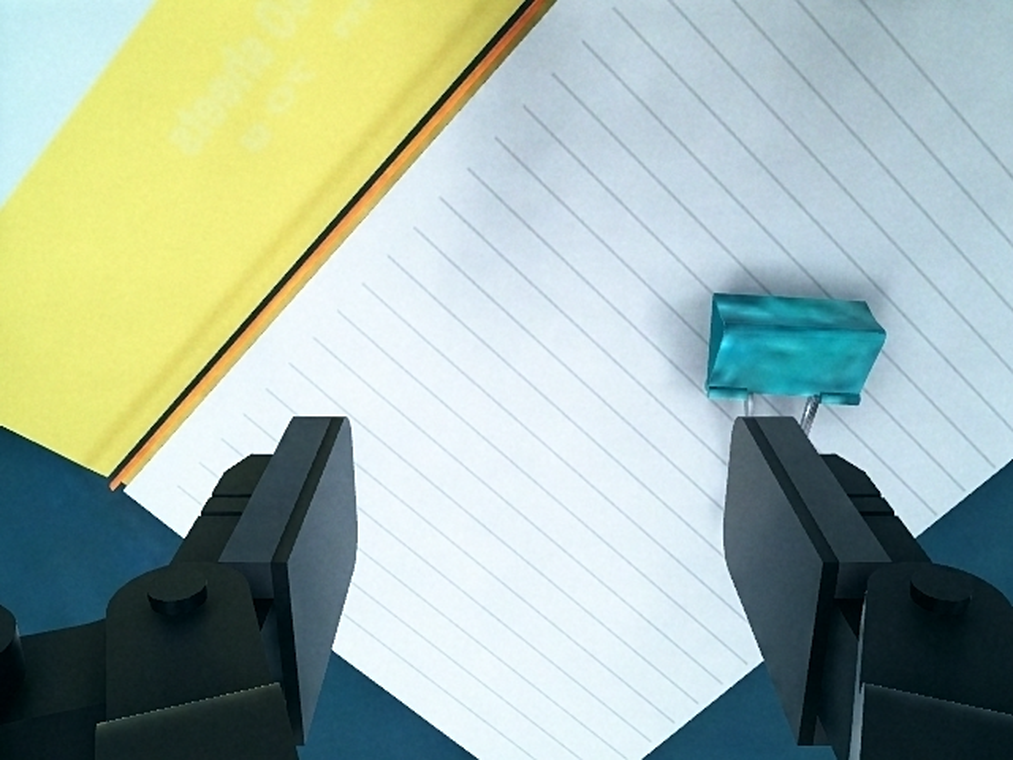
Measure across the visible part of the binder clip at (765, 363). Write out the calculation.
Real span ≈ 3.2 cm
Opposite edges: (707, 360), (870, 371)
Span in pixels = √((870 − 707)² + (371 − 360)²) = 163 px
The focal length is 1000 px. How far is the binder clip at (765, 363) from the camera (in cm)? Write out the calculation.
Distance = focal length × real span ÷ span in pixels = 1000 × 3.2 ÷ 163 = 19.6 cm
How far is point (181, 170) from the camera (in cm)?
19.2
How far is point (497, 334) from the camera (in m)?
0.21
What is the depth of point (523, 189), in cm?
19.9
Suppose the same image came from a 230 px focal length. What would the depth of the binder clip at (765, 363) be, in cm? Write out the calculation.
Distance = focal length × real span ÷ span in pixels = 230 × 3.2 ÷ 163 = 4.5 cm
